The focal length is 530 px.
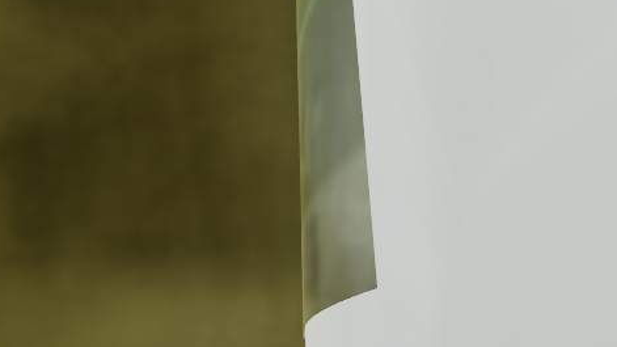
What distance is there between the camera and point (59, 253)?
0.547ft

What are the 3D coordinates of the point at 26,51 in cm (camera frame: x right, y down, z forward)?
(-10.4, -4.5, 18.8)

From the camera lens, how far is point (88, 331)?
160mm

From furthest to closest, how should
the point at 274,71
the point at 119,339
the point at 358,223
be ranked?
the point at 274,71 > the point at 119,339 > the point at 358,223

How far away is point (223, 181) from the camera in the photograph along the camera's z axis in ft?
0.582

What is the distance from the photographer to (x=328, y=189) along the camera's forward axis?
6.6cm

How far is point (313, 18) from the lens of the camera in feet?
0.263

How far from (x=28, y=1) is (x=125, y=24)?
3.9cm

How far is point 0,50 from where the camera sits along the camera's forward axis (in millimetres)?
188

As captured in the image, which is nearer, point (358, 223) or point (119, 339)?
point (358, 223)

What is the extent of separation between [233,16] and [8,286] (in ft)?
0.404

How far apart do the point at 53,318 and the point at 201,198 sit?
6.2 centimetres

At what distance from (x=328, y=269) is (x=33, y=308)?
139 mm

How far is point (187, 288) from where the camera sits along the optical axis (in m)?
0.166

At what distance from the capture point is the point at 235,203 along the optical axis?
0.175 metres

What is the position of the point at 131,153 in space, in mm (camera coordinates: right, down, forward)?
(-62, -7, 178)

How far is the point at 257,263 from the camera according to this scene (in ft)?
0.556

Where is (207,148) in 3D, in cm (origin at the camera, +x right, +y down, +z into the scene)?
(-3.5, -0.9, 18.1)

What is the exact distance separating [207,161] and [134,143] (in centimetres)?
2.7

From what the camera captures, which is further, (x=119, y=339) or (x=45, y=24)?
(x=45, y=24)

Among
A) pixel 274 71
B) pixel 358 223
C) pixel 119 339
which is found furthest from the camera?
pixel 274 71

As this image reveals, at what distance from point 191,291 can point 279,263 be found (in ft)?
0.098
